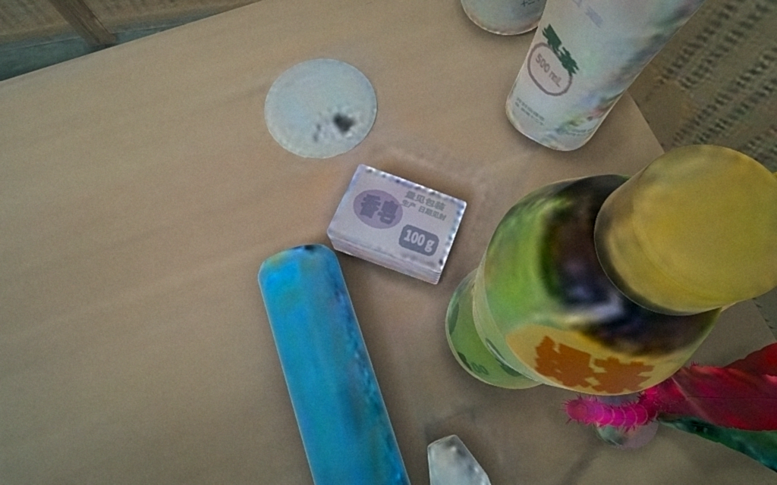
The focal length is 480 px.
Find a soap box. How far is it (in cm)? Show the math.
Location: (375, 229)
Edges: (339, 203), (452, 244)
Size in pixels = √((452 − 339)² + (244 − 203)²) = 120 px
Real size ≈ 6.6 cm
Depth = focal length × real size / size in pixels = 480 × 6.6 / 120 = 26.4 cm
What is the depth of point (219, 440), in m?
0.269
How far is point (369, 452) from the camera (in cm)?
22.7
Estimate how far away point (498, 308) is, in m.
0.142
